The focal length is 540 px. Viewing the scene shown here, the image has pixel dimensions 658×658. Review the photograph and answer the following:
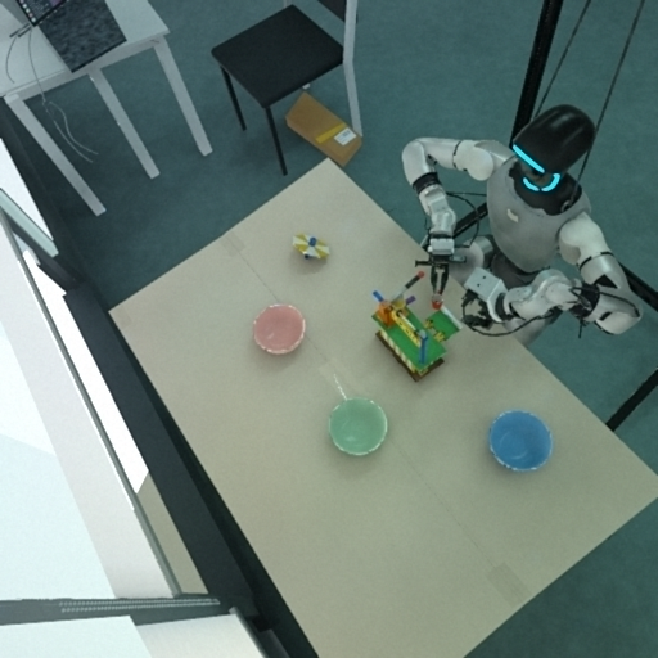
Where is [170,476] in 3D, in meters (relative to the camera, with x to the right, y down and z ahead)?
(-0.554, 0.513, 1.896)

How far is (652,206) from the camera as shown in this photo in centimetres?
234.9

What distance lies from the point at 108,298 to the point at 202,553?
1260 millimetres

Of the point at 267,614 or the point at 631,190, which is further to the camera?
the point at 631,190

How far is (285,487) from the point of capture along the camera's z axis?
1.238 m

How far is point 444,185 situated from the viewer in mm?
2528

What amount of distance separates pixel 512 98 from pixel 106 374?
230.3 cm

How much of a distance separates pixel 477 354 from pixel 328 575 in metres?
0.611

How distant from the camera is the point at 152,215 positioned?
8.715 feet

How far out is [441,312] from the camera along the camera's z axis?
4.257 feet

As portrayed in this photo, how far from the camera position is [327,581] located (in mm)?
1143

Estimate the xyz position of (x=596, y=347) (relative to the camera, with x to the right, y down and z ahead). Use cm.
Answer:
(103.6, 7.2, 210.1)

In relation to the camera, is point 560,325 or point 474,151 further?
point 560,325

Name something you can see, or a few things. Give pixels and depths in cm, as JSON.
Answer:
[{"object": "blue bowl", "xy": [524, 446], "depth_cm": 121.1}, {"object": "green bowl", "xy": [354, 423], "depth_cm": 128.0}, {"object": "pink bowl", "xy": [289, 327], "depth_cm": 141.0}]

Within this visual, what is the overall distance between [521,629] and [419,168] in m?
1.455

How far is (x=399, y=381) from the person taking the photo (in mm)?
1318

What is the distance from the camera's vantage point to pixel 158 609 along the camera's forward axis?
40.25 inches

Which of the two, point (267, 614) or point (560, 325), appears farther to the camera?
point (560, 325)
